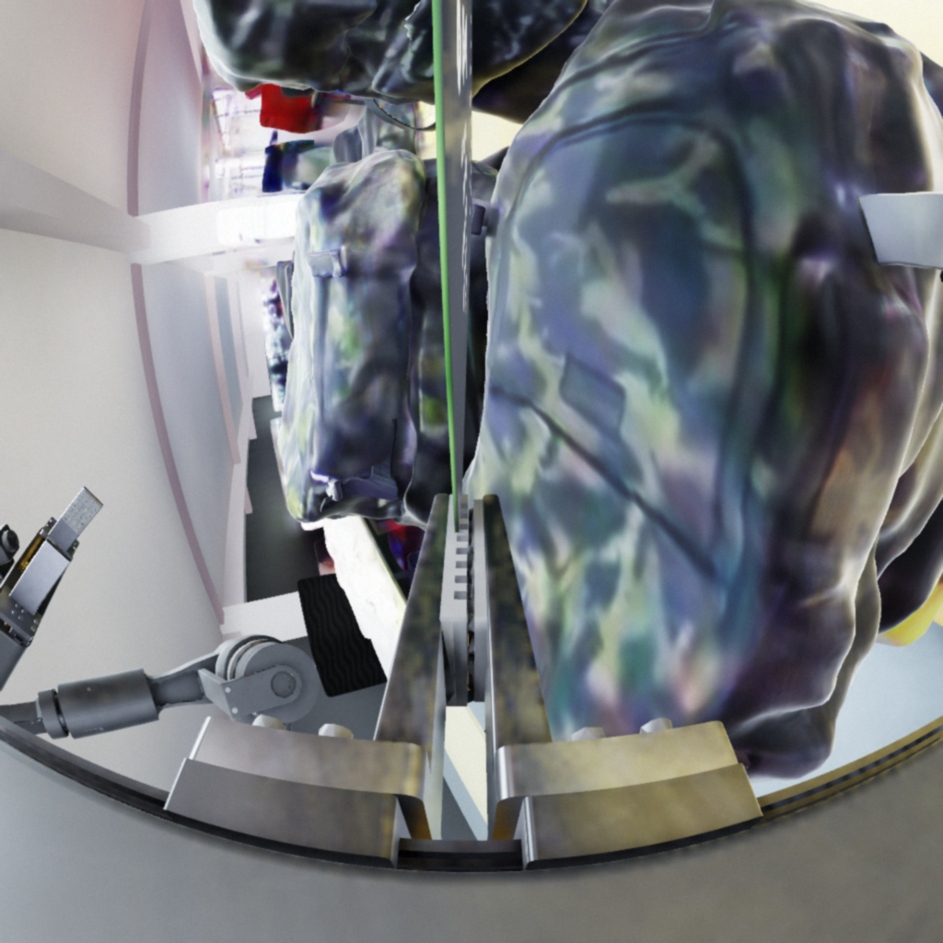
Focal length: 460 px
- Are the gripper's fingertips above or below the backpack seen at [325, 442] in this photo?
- Below.
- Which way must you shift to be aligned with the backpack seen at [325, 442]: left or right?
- Left.
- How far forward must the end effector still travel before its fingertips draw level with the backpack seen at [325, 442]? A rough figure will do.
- ~35 cm.
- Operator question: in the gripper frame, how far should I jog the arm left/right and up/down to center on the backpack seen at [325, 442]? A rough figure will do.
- 15 cm to the left; 12 cm down.
